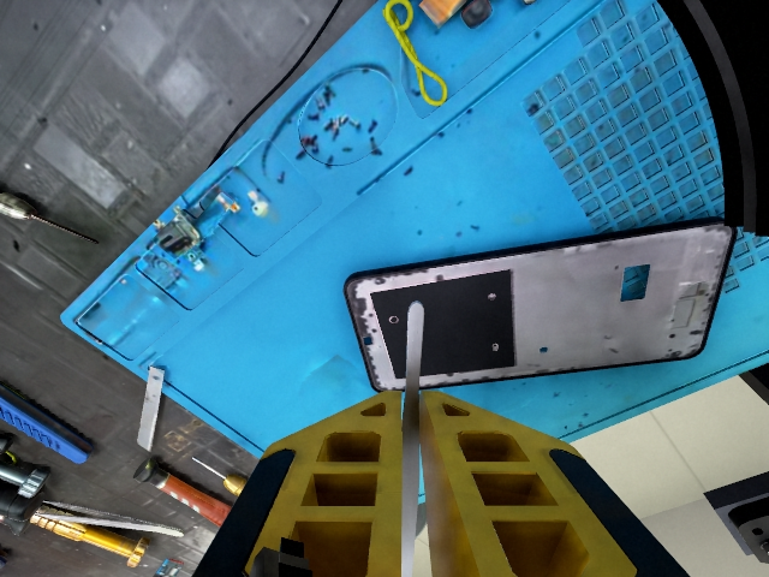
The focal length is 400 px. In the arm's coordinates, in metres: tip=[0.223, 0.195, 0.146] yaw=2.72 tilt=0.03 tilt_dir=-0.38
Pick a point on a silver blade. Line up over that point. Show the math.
Silver blade: at (149, 409)
Spot straight below the gripper: (405, 253)
Offset right in the picture ≈ -0.149 m
Offset up in the picture ≈ -0.104 m
Picture right, in the arm's axes = (cos(yaw), sin(yaw)) = (cos(2.72), sin(2.72)) = (-0.912, 0.409)
Picture up, in the arm's axes = (-sin(yaw), cos(yaw)) = (-0.409, -0.912)
Move = offset right × picture right + offset up × picture up = -0.149 × (-0.912, 0.409) + (-0.104) × (-0.409, -0.912) = (0.178, 0.034) m
Target = tip + move = (0.223, 0.195) + (0.178, 0.034) = (0.401, 0.229) m
Distance to move = √(0.178² + 0.034²) = 0.181 m
Lined up to begin with (within 0.02 m)? 0.181 ≥ 0.02, so no
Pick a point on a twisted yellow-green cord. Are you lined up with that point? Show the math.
Twisted yellow-green cord: at (399, 33)
Spot straight below the gripper: (405, 253)
Offset right in the picture ≈ -0.004 m
Offset up in the picture ≈ 0.083 m
Picture right, in the arm's axes = (cos(yaw), sin(yaw)) = (cos(2.72), sin(2.72)) = (-0.912, 0.409)
Picture up, in the arm's axes = (-sin(yaw), cos(yaw)) = (-0.409, -0.912)
Move = offset right × picture right + offset up × picture up = -0.004 × (-0.912, 0.409) + 0.083 × (-0.409, -0.912) = (-0.030, -0.077) m
Target = tip + move = (0.223, 0.195) + (-0.030, -0.077) = (0.193, 0.118) m
Distance to move = √((-0.030)² + (-0.077)²) = 0.083 m
Lined up (within 0.02 m)? 0.083 ≥ 0.02, so no
